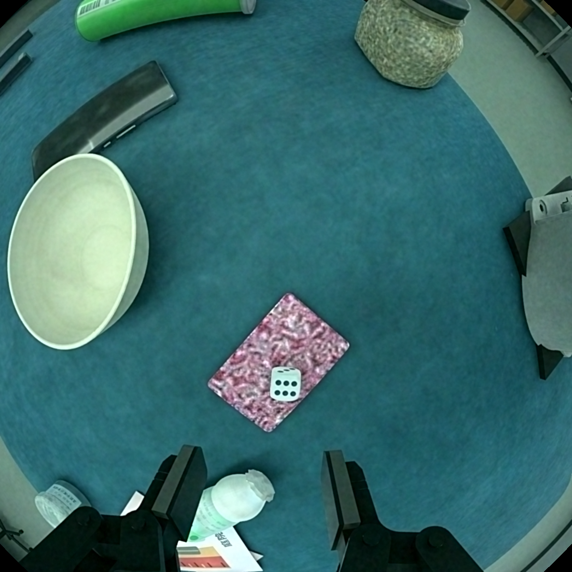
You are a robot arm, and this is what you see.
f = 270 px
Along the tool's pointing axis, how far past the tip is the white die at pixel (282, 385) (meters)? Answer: Around 0.063 meters forward.
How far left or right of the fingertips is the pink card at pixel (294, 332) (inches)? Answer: It comes to 0.6 inches to the right.
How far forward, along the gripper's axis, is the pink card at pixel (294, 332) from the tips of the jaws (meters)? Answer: 0.086 meters.
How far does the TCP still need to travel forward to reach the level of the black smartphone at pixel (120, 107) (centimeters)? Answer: 11.0 centimeters.
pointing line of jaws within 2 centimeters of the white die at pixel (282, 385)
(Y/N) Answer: Y
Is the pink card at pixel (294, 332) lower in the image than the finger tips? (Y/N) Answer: N.
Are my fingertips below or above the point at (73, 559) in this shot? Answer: The fingertips appear above the point at (73, 559) in the shot.
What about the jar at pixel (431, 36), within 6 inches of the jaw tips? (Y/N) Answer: N
